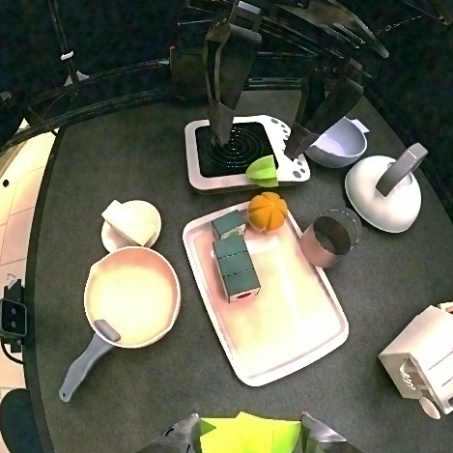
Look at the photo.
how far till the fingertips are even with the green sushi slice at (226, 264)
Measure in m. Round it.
0.18 m
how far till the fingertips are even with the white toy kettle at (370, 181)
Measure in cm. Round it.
26 cm
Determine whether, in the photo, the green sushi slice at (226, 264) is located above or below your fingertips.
Above
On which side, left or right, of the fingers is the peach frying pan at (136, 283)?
Left
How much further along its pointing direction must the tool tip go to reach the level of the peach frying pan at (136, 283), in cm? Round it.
19 cm
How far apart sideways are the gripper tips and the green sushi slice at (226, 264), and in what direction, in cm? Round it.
Left 3 cm
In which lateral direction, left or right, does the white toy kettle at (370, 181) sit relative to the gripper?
Right
